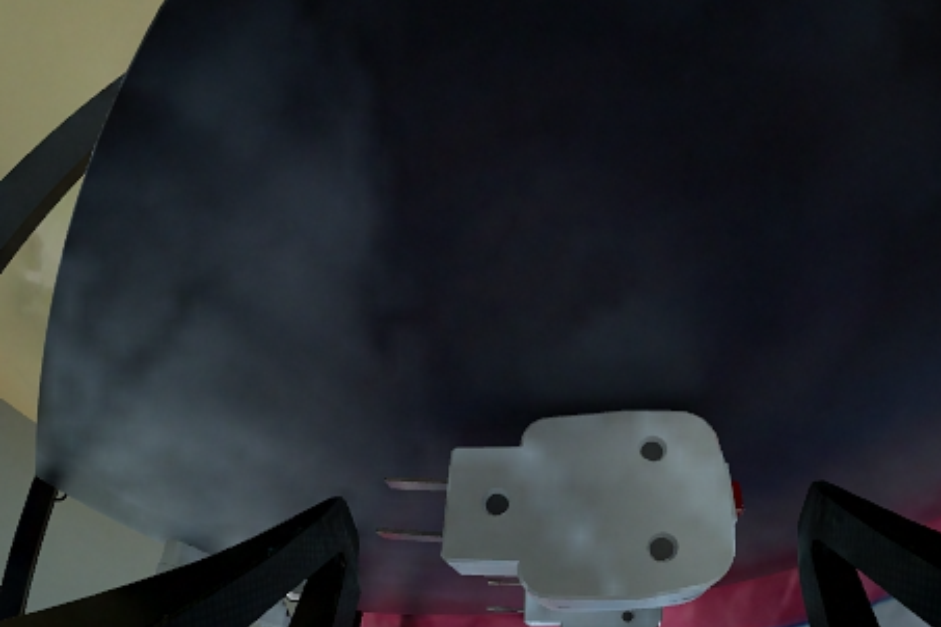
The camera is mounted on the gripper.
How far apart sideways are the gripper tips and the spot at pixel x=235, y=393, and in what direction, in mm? 87 millimetres left
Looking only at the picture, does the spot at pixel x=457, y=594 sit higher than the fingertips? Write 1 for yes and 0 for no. 0
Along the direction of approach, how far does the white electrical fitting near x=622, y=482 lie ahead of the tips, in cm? about 1.0 centimetres
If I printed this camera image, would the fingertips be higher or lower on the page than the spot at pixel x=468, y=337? lower
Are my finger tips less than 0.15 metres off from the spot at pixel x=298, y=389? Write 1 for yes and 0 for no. 1
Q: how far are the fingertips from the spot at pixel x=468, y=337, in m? about 0.043 metres
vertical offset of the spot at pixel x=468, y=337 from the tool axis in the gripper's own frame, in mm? 36 millimetres up
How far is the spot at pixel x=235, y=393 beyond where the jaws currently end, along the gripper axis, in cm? about 2.3 centimetres
